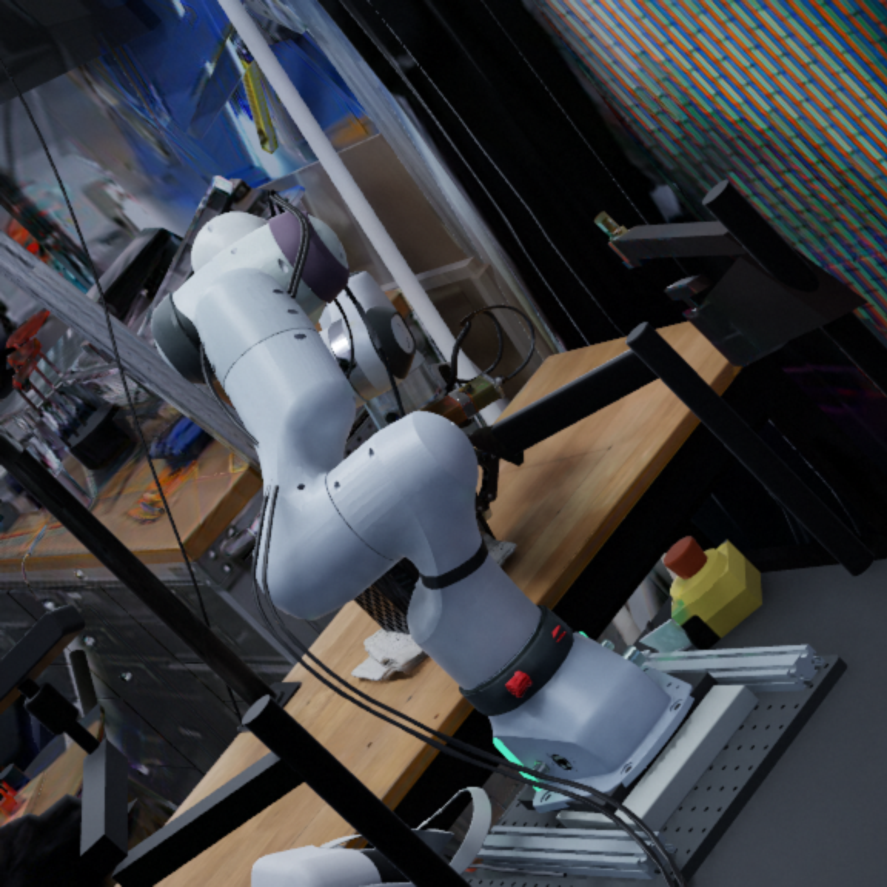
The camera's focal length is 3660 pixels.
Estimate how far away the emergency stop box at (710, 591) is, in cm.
376.9
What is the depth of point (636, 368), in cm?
355.1
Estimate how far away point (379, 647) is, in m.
4.273
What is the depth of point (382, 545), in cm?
353.3
